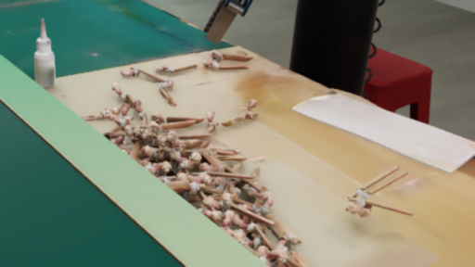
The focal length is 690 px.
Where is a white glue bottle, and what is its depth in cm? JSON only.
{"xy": [48, 69], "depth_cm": 84.9}
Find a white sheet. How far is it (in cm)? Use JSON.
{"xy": [408, 134], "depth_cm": 81.4}
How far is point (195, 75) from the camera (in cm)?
93.9
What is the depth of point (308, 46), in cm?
135.1
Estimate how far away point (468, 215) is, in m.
0.666
